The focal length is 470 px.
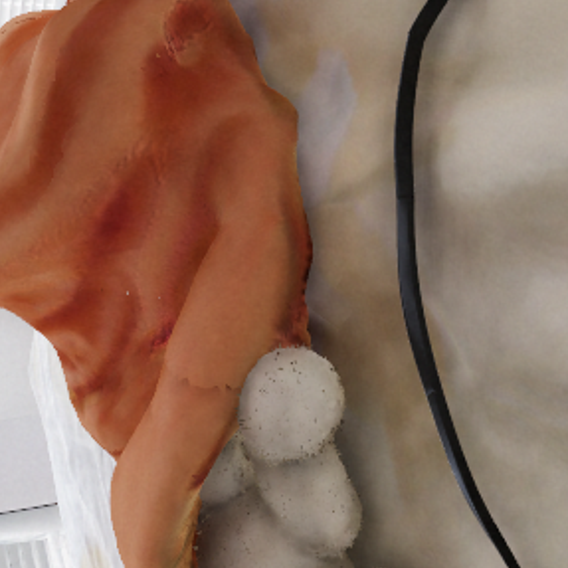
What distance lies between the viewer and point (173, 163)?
0.181m

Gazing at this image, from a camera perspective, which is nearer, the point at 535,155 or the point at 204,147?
the point at 535,155

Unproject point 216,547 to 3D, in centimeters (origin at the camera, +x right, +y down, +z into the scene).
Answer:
(-2.1, 9.5, 15.1)

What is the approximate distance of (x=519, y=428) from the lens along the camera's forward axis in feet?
0.378

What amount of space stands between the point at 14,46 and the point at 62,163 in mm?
141

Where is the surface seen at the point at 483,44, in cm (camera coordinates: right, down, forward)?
(5.9, -6.7, 11.6)

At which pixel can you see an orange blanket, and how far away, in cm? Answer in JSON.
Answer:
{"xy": [131, 222], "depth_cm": 19.1}

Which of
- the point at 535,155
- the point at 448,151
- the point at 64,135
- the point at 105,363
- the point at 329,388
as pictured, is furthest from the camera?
the point at 105,363

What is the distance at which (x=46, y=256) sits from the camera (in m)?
0.175

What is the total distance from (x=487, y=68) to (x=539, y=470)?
4.20 inches

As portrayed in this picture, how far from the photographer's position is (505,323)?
0.361 ft

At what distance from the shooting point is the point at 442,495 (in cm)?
13.0

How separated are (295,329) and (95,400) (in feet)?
0.595

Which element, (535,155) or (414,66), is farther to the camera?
(414,66)

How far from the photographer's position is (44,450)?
1.275m

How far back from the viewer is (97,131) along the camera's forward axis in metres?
0.162

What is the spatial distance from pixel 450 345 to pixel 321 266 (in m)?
0.052

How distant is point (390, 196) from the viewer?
13.3cm
